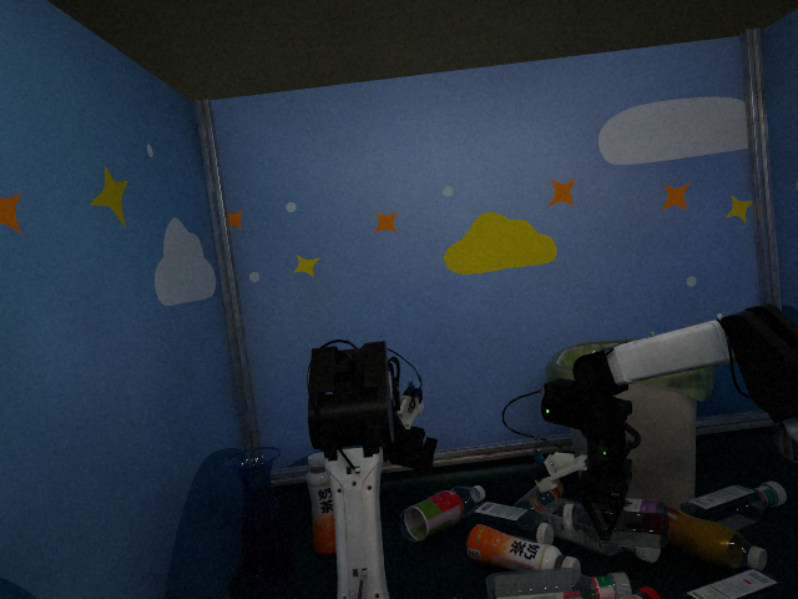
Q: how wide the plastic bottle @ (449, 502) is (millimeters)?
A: 64 mm
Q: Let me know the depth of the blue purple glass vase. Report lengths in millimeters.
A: 983 mm
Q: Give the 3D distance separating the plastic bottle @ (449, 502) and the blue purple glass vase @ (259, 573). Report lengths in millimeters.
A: 369 mm
